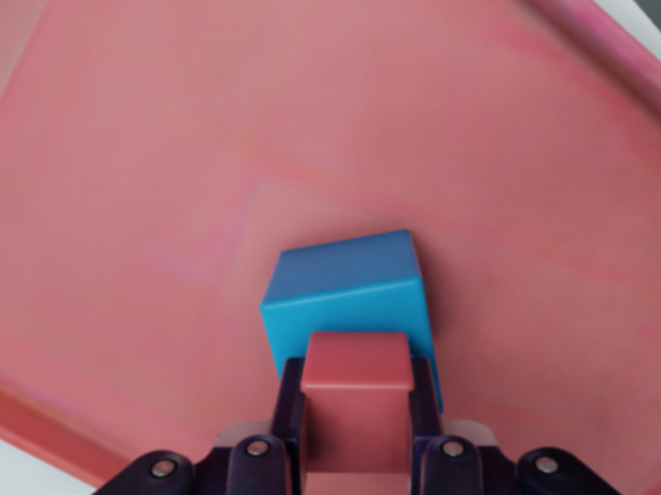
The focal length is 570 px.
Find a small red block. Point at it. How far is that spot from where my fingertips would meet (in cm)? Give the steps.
Where the fingertips would meet: pixel (357, 385), depth: about 16.9 cm
Small red block: pixel (337, 384), depth: about 14.6 cm
Forward = object depth - fingertip depth = 14.6 - 16.9 = -2.3 cm
Right of the fingertips: about -0.5 cm
Down from the fingertips: about -0.5 cm
Straight-line distance = sqrt(forward^2 + right^2 + down^2) = sqrt((-2.3)^2 + (-0.5)^2 + (-0.5)^2) = 2.4 cm
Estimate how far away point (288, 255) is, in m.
0.209
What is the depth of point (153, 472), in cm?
11.5
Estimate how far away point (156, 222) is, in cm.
21.3
